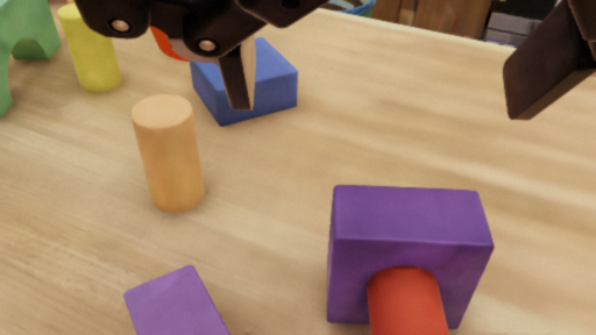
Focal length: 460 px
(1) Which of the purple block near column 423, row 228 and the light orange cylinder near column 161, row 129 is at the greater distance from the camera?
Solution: the light orange cylinder
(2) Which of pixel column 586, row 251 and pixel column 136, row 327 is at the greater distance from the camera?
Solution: pixel column 586, row 251
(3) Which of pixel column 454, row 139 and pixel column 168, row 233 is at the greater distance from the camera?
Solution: pixel column 454, row 139
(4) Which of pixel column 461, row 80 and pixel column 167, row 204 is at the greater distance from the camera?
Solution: pixel column 461, row 80
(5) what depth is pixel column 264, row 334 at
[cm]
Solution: around 26.0 cm
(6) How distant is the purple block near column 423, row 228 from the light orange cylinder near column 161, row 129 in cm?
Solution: around 16.2 cm
